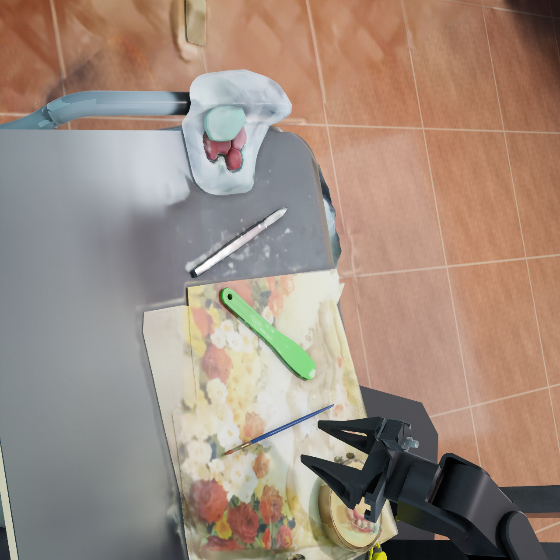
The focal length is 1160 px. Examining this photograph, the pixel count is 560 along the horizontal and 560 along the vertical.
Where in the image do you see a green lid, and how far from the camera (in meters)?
(225, 126), 1.329 meters

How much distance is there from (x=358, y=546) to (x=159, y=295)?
392 millimetres

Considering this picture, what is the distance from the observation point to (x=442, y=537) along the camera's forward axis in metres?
2.931

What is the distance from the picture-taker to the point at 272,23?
2.791 m

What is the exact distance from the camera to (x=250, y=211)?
137.2 centimetres

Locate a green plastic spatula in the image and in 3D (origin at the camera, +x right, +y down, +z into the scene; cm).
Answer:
[286, 347], at (0.8, 8.0, 136.9)

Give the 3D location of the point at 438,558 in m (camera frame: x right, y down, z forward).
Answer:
(0.284, 0.500, 2.074)

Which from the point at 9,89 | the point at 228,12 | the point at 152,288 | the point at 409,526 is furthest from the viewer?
the point at 228,12

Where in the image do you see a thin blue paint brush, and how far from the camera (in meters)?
(234, 450), 1.286 meters

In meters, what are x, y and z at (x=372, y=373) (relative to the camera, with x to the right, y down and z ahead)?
(0.229, 0.231, 2.845)

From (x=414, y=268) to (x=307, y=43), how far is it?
0.641m

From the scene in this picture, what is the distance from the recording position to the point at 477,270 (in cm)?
321.2

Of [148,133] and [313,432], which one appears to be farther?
[313,432]

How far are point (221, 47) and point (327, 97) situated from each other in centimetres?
34.9

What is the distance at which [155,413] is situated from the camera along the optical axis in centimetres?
122.9

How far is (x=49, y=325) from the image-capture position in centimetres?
115.5

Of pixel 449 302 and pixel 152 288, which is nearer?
pixel 152 288

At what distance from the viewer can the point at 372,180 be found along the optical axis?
9.708 feet

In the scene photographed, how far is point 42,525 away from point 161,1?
1672 millimetres

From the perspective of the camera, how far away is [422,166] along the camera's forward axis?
3.114m
